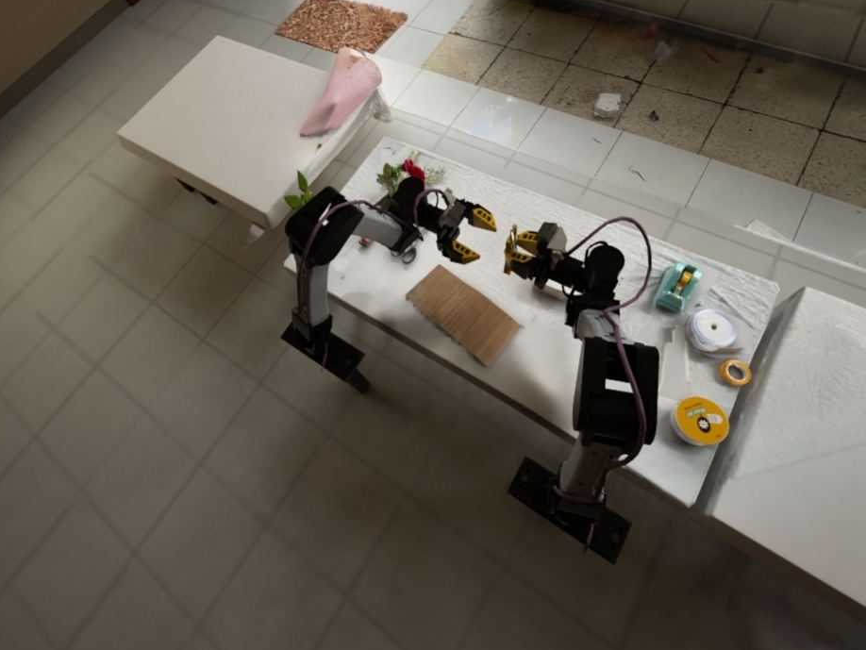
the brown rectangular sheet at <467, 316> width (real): 4.9 in
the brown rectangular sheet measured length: 10.2 in
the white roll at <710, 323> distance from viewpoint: 38.4 in
